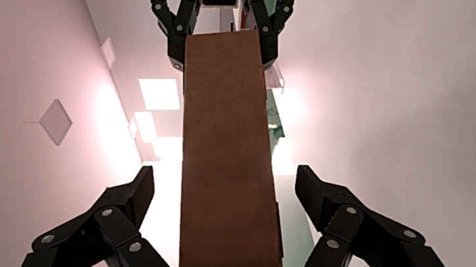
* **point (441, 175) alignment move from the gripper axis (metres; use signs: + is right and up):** +0.22, -0.04
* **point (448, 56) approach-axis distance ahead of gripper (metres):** 0.09
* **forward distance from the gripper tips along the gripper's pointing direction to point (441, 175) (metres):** 0.05
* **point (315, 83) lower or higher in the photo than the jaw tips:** higher
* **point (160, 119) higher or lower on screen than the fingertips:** higher
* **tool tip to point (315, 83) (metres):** 0.44
